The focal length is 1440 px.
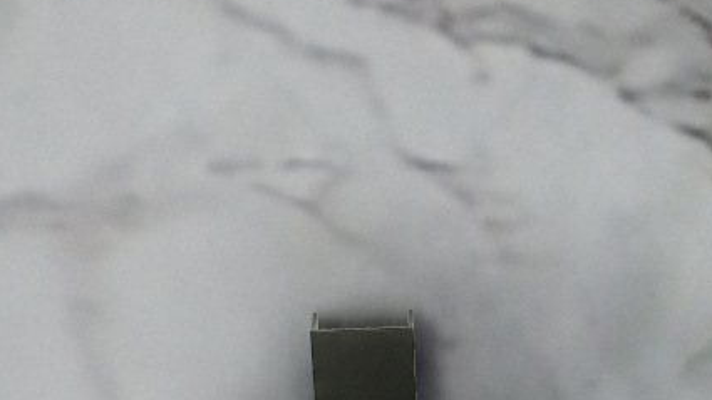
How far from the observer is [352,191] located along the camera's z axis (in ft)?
0.489

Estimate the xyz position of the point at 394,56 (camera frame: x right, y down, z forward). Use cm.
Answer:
(0.4, -1.4, 14.4)

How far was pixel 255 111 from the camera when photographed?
0.481 ft

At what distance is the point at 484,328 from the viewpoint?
15.4 cm

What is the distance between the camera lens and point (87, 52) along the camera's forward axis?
145mm

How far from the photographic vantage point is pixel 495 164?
14.8cm

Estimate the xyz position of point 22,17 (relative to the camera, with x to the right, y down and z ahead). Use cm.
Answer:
(-3.2, -1.8, 14.4)

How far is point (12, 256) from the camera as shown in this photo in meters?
0.152

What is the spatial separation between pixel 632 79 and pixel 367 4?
2.8cm

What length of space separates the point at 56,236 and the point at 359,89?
3.5cm

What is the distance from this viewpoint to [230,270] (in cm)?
15.2

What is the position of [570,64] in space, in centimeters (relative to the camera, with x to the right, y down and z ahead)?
(2.2, -1.4, 14.4)

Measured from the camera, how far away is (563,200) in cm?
14.9

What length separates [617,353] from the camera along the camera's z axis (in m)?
0.154
